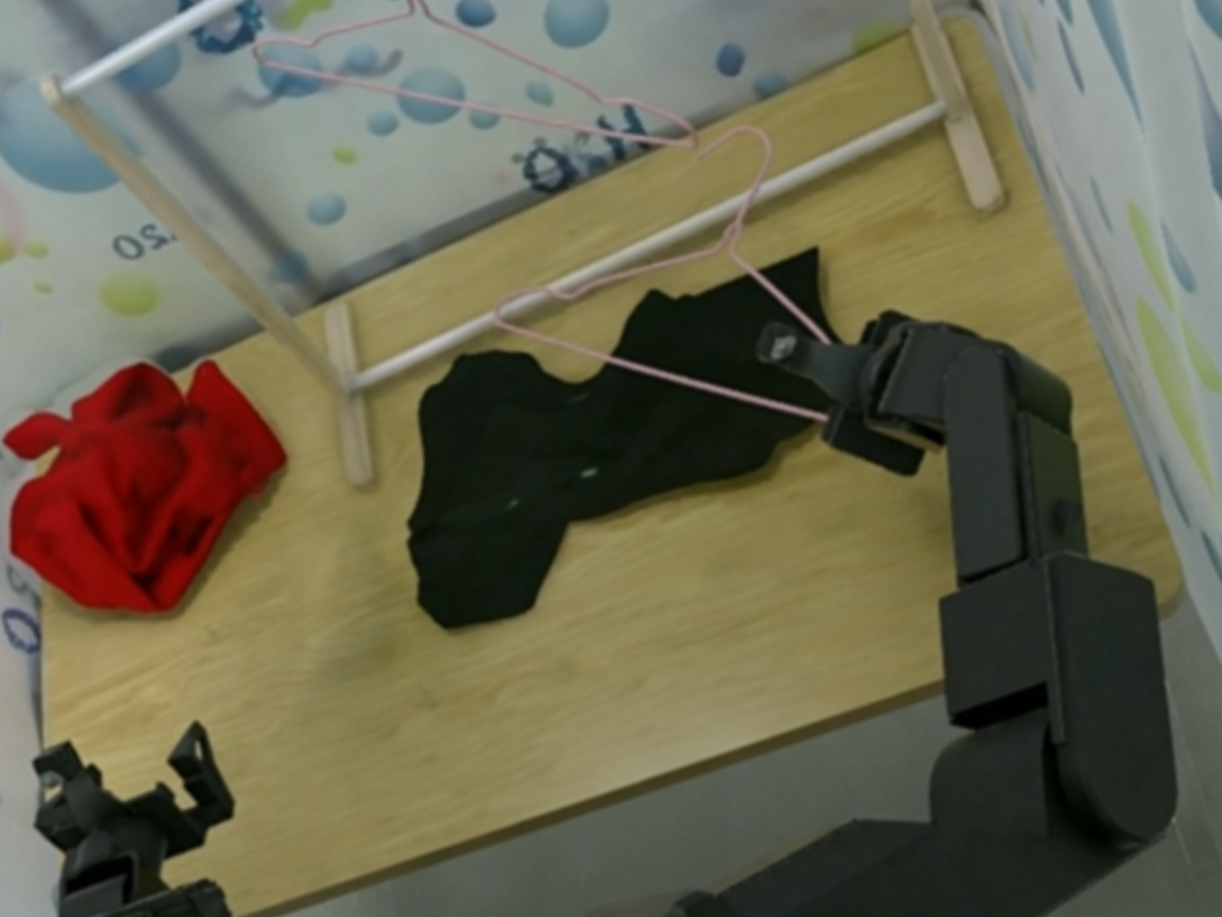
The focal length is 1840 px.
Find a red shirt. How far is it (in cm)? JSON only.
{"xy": [134, 514], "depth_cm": 168.8}
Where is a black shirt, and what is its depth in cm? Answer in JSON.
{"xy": [475, 567], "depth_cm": 156.4}
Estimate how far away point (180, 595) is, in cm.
170.6
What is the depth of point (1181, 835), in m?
1.802
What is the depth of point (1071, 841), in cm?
100.8
